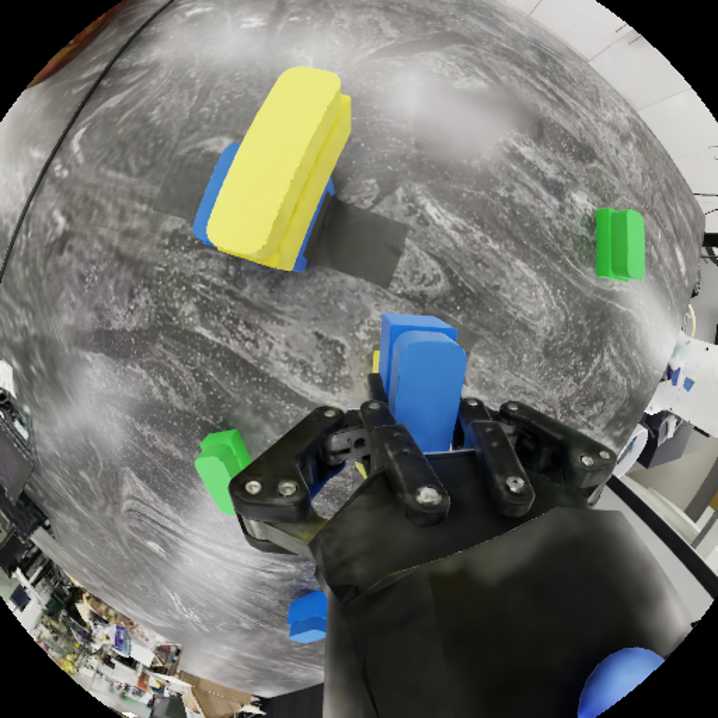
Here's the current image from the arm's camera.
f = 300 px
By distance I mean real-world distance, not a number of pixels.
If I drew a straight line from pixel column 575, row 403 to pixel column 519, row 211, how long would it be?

It's about 18cm.

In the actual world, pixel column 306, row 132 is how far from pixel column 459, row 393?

~12cm

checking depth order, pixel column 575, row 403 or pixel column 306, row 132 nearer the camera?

Pixel column 306, row 132.

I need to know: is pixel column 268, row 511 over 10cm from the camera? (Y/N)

N

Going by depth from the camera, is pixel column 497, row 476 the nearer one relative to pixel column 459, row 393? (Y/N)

Y

